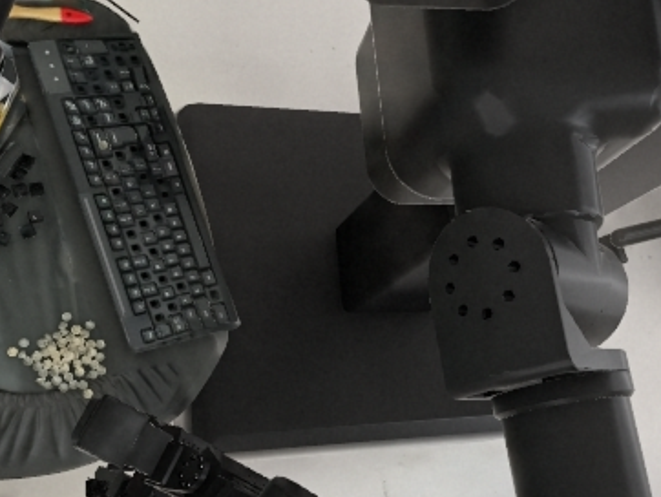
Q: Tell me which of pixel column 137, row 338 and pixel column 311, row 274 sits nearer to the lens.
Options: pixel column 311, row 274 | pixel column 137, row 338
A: pixel column 137, row 338
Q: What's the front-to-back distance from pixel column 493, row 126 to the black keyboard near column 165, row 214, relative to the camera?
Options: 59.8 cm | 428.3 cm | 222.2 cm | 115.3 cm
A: 59.8 cm
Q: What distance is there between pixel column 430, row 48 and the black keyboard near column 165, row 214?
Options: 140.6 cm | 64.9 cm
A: 64.9 cm
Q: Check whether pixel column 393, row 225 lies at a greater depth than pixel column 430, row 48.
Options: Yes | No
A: Yes
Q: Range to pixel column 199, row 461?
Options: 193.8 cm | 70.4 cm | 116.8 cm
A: 70.4 cm
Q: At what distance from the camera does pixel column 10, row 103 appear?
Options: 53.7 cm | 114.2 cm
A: 114.2 cm
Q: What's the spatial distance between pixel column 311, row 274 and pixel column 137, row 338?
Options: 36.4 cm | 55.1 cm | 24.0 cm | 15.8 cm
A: 36.4 cm
